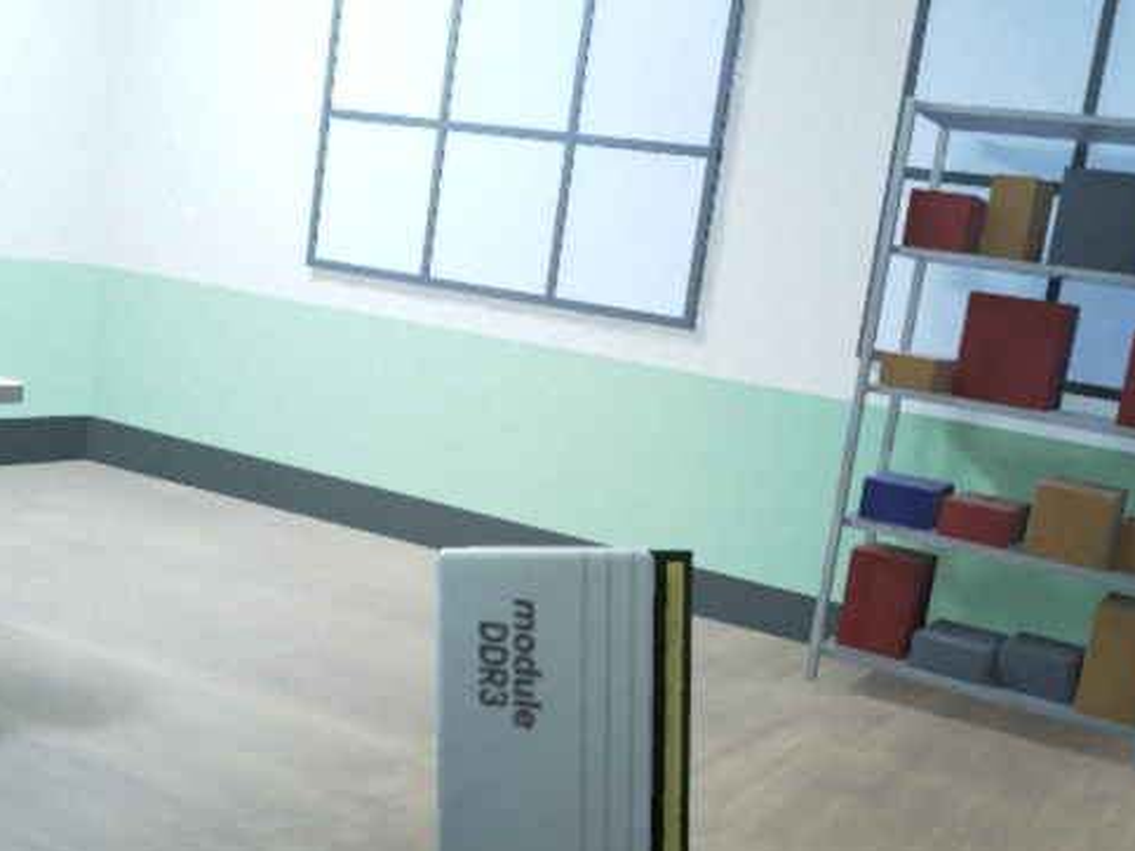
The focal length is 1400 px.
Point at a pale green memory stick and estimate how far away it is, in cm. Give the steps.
Location: (532, 774)
Edges: (437, 781), (687, 781)
Size in the image = 687 - 437 = 250 px
Real size ~ 3.1 cm
Distance from the camera = focal length * real size / size in the image = 1400 * 3.1 / 250 = 17.4 cm
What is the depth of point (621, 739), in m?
0.17
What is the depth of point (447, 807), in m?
0.17
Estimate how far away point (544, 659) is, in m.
0.17
